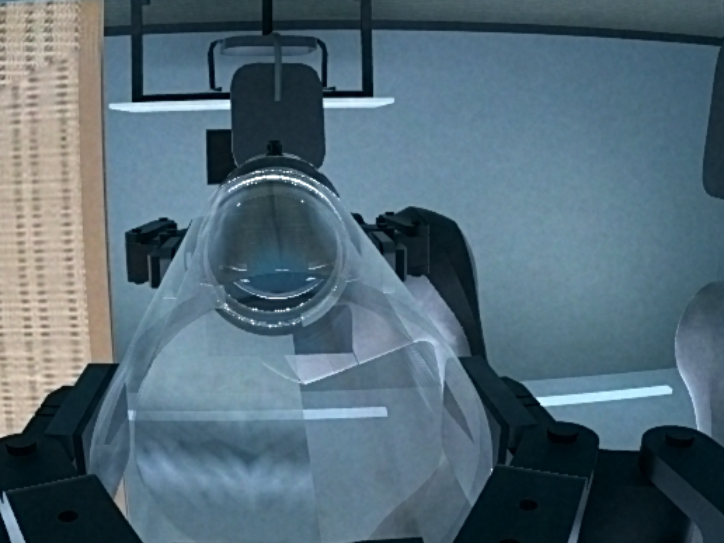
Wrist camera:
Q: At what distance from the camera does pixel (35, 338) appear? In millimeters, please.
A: approx. 897 mm
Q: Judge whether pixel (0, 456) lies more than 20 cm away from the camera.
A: no
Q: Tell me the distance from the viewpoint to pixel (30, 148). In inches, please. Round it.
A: approx. 34 in
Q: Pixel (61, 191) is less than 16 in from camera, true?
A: no
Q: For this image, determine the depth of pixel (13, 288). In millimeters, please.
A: approx. 880 mm
